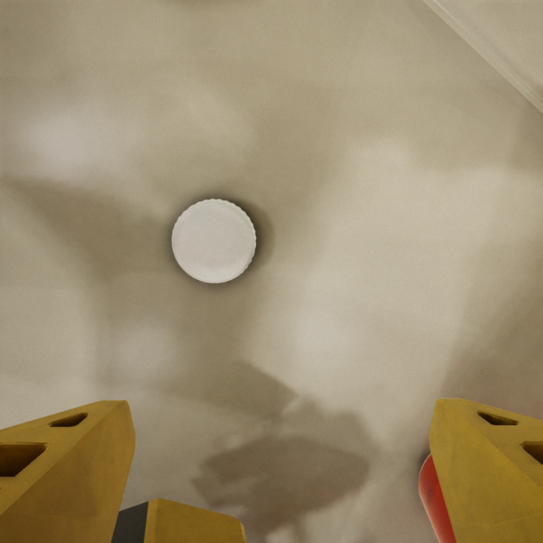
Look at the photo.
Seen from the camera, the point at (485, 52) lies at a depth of 173 millimeters.
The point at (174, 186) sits 189 millimeters from the camera.
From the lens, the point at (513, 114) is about 180 millimeters away.
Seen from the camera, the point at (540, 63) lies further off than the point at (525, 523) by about 100 millimeters.
